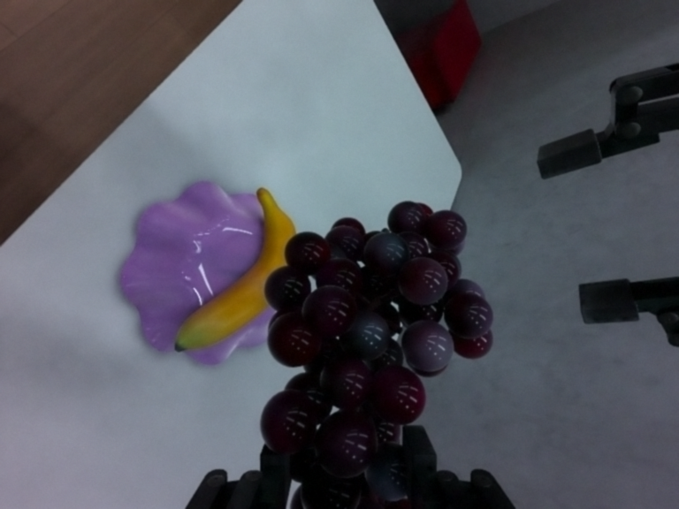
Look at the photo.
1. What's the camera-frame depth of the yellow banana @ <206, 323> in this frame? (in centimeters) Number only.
35.3
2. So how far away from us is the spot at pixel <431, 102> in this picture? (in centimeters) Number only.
117.3
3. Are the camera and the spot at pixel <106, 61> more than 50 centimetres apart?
Yep.
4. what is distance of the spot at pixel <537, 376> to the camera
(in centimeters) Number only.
58.2
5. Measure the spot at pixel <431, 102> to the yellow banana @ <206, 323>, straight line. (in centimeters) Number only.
107.3
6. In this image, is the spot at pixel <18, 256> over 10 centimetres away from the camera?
Yep.
